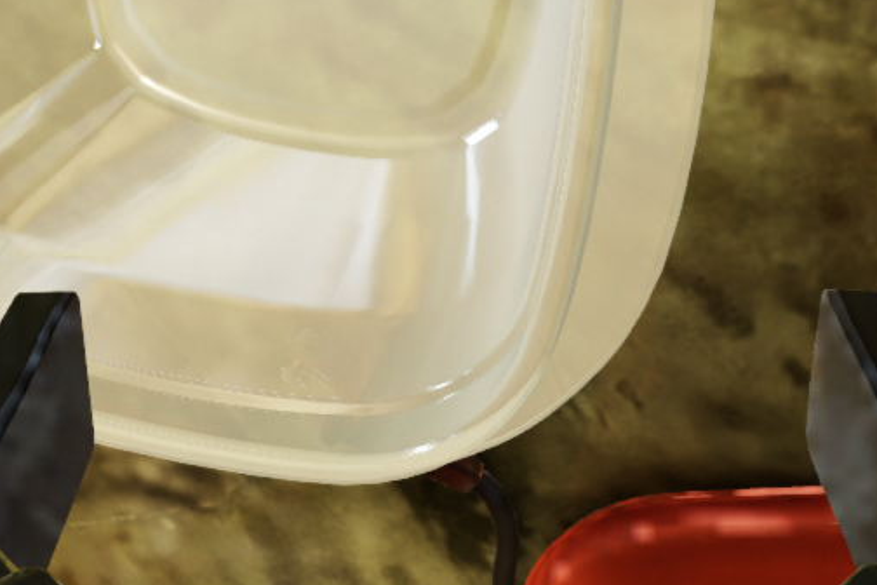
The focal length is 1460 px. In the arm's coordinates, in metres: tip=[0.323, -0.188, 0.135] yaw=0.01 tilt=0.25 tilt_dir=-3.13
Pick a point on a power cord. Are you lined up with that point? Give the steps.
Power cord: at (493, 500)
Spot straight below the gripper: (560, 93)
Error right in the picture ≈ -0.019 m
Error up in the picture ≈ -0.120 m
Picture right, in the arm's axes = (cos(yaw), sin(yaw)) = (cos(0.01), sin(0.01)) = (1.000, 0.010)
Picture up, in the arm's axes = (-sin(yaw), cos(yaw)) = (-0.010, 1.000)
Move = error right × picture right + error up × picture up = -0.019 × (1.000, 0.010) + (-0.120) × (-0.010, 1.000) = (-0.018, -0.120) m
Goal = tip + move = (0.323, -0.188) + (-0.018, -0.120) = (0.305, -0.308) m
Length of the move = √((-0.018)² + (-0.120)²) = 0.121 m
Lined up (within 0.02 m)? 0.121 ≥ 0.02, so no
